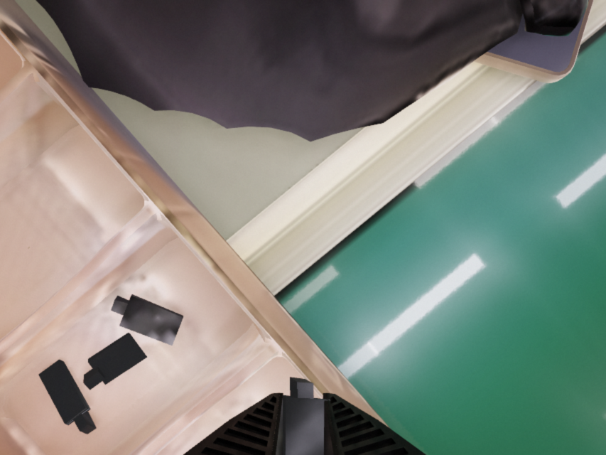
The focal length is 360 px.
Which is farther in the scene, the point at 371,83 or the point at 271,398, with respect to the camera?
the point at 371,83

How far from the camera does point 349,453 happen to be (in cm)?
9.9

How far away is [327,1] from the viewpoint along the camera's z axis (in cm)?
15.5

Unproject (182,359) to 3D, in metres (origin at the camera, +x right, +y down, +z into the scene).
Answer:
(-0.065, 0.071, 0.192)

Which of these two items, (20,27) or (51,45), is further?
(51,45)

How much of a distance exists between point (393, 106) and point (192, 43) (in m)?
0.101

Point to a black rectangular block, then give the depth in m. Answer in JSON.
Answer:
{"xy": [126, 358], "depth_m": 0.188}

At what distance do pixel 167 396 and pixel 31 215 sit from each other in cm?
12.1

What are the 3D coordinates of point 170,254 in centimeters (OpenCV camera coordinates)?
(-7.2, 1.4, 19.1)

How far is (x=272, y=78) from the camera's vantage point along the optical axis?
17.2 centimetres

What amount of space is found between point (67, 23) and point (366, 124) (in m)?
0.160

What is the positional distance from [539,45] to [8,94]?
25.7 centimetres

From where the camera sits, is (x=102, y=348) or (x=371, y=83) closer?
(x=371, y=83)

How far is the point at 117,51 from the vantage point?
0.586 ft

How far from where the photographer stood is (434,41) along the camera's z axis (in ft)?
0.540

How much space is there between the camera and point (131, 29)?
175 mm

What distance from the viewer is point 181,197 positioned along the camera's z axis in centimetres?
18.3

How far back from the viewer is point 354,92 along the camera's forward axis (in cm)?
17.2
